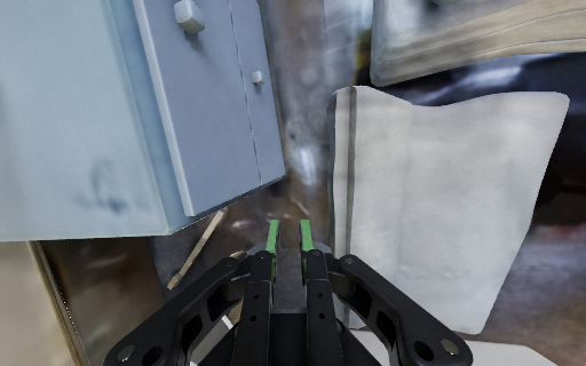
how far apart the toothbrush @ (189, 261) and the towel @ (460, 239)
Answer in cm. 29.8 cm
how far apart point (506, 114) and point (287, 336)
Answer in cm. 18.0 cm
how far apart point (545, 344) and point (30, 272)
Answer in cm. 49.4 cm
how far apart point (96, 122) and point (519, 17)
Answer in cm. 20.9 cm
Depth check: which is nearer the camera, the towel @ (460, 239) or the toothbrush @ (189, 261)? the towel
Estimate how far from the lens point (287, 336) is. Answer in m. 0.071 m
